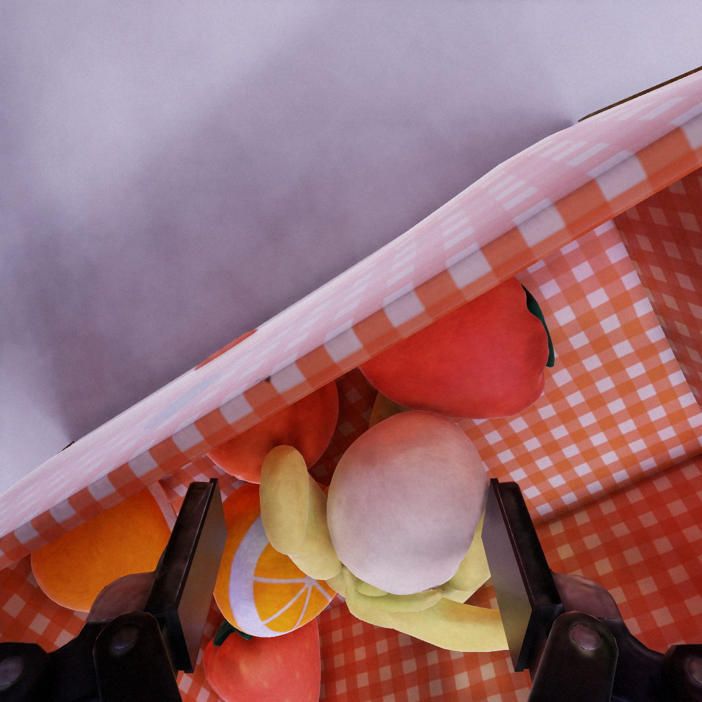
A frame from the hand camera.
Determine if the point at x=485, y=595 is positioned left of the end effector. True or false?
False.
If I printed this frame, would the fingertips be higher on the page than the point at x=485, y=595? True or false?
True.
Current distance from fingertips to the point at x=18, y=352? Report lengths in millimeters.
136 mm.
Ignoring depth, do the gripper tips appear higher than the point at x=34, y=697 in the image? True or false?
True.
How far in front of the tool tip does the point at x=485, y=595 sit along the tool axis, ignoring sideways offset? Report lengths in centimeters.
2.6 cm.
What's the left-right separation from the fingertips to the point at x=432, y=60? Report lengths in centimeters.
2.2 cm right.
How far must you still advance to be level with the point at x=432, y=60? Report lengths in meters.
0.059 m.
